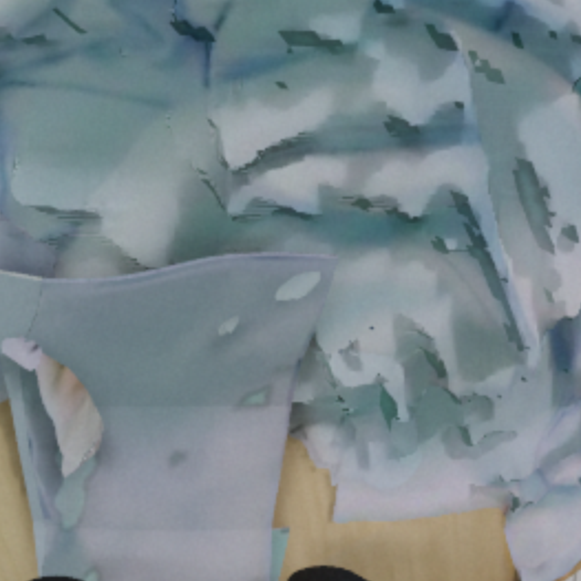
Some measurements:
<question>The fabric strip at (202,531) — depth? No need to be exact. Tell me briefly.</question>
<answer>I'd say 0.18 m.</answer>
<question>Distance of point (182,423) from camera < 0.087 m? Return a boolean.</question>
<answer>false</answer>
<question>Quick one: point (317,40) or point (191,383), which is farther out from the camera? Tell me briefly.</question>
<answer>My answer is point (191,383).</answer>
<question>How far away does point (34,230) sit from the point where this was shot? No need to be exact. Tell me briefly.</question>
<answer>About 0.13 m.</answer>
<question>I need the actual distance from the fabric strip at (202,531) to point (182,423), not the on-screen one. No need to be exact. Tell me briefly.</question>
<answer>Around 0.05 m, point to point.</answer>
